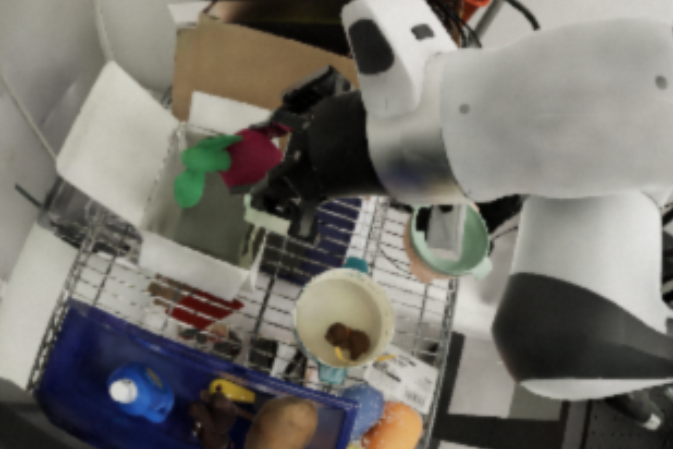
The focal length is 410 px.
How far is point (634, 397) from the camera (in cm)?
47.9
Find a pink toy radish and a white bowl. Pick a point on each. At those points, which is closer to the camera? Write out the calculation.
Pink toy radish: pixel (210, 153), depth ≈ 33.6 cm
White bowl: pixel (345, 288), depth ≈ 55.0 cm
Depths: 33.6 < 55.0
Answer: pink toy radish
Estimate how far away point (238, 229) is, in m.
0.465
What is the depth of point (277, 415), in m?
0.363
